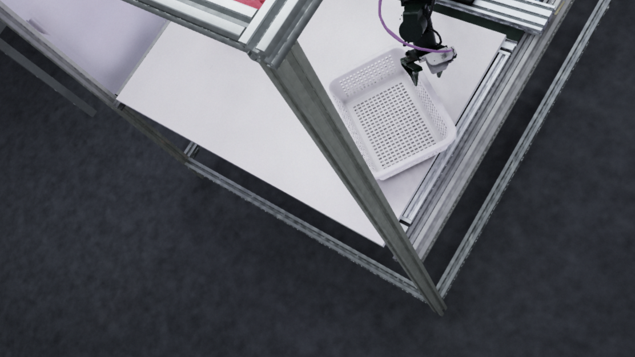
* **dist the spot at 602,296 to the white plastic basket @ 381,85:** 1.11 m
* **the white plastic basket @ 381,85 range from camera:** 1.79 m
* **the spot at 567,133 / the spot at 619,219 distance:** 0.39 m
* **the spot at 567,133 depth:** 2.36 m
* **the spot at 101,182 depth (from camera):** 2.95 m
